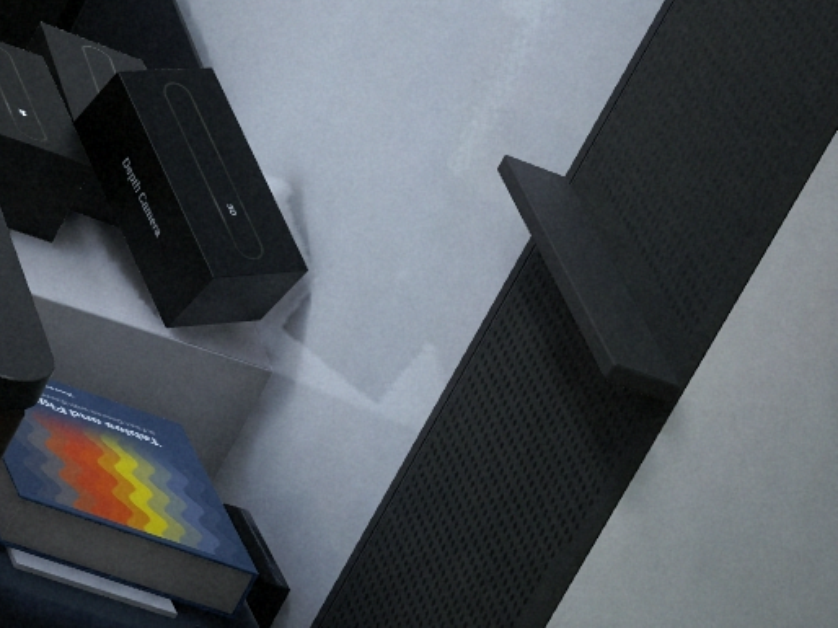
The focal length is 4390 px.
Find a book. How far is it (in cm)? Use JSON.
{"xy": [111, 526], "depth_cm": 320.2}
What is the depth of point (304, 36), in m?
3.744
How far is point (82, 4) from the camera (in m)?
4.226
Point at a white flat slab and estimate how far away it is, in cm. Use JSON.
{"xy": [110, 586], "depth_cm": 321.2}
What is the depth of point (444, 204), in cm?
334.9
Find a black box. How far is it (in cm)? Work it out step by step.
Location: (198, 178)
Opposite edges: (132, 70), (246, 321)
Size in pixels = sqrt((246 - 132)^2 + (321 - 70)^2) = 276 px
True size: about 22.3 cm
Distance from the camera = focal length * true size / size in pixels = 4390 * 22.3 / 276 = 354.7 cm
